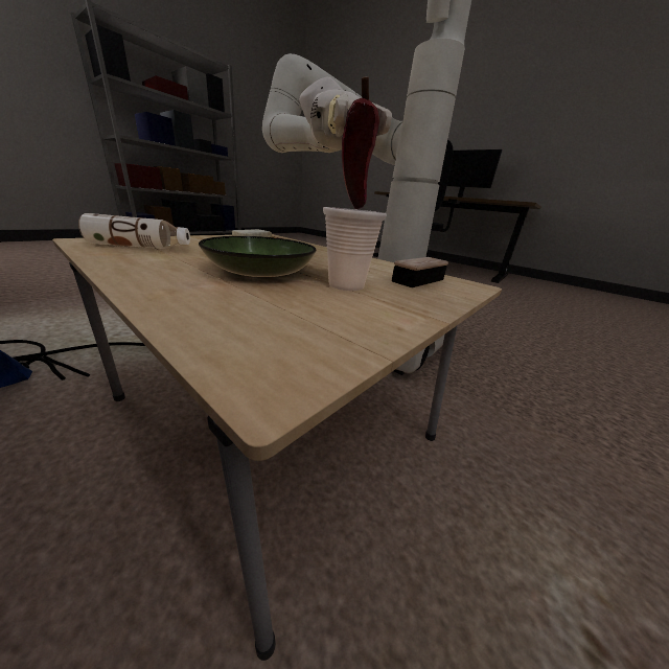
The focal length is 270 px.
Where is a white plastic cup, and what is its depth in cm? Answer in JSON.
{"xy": [354, 248], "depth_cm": 42.2}
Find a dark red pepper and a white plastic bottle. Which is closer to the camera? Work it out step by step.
Dark red pepper: pixel (356, 120), depth ≈ 35.9 cm
White plastic bottle: pixel (124, 226), depth ≈ 58.2 cm
Depths: 35.9 < 58.2
Closer to the camera: dark red pepper
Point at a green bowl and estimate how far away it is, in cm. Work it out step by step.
Pixel: (227, 255)
Endpoints: (206, 256), (312, 256)
Size in pixels = 312 − 206 = 106 px
Real size ≈ 17.1 cm
Depth = focal length × real size ÷ size in pixels = 270 × 17.1 ÷ 106 = 43.6 cm
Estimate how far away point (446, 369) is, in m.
0.683
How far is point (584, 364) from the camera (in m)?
1.288
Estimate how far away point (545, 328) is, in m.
1.670
